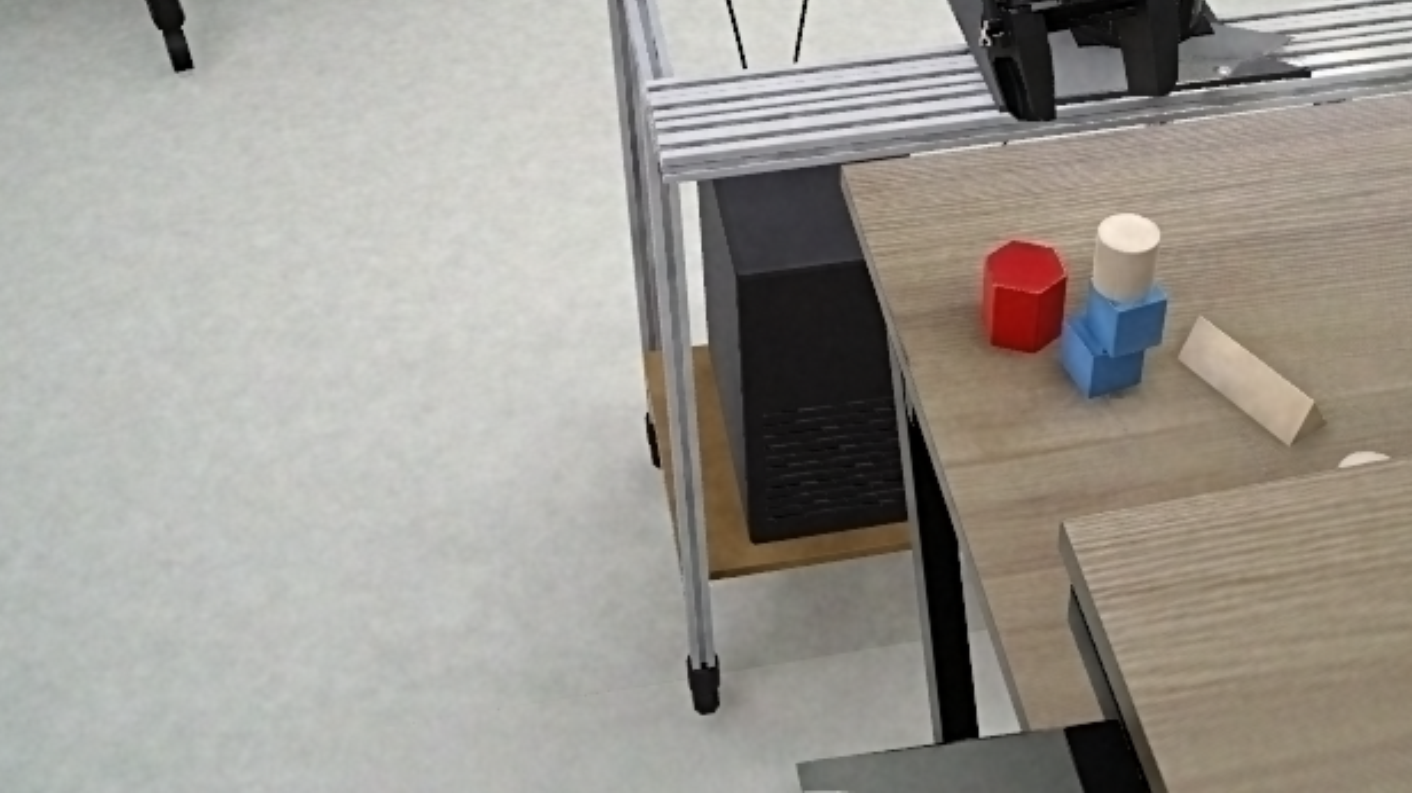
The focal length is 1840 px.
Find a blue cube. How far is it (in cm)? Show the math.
Pixel: (1099, 377)
Edge pixels: (1061, 339), (1134, 385)
Size in pixels = √((1134 − 1061)² + (385 − 339)²) = 86 px
Physical size ≈ 4.2 cm
Distance = focal length × physical size ÷ size in pixels = 1840 × 4.2 ÷ 86 = 89.9 cm
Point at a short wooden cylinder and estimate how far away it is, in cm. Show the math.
Pixel: (1119, 278)
Edge pixels: (1121, 302), (1131, 213)
Size in pixels = √((1131 − 1121)² + (302 − 213)²) = 90 px
Physical size ≈ 4.2 cm
Distance = focal length × physical size ÷ size in pixels = 1840 × 4.2 ÷ 90 = 85.9 cm
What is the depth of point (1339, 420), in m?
0.881
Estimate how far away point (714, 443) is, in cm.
163.6
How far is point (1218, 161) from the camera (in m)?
1.040
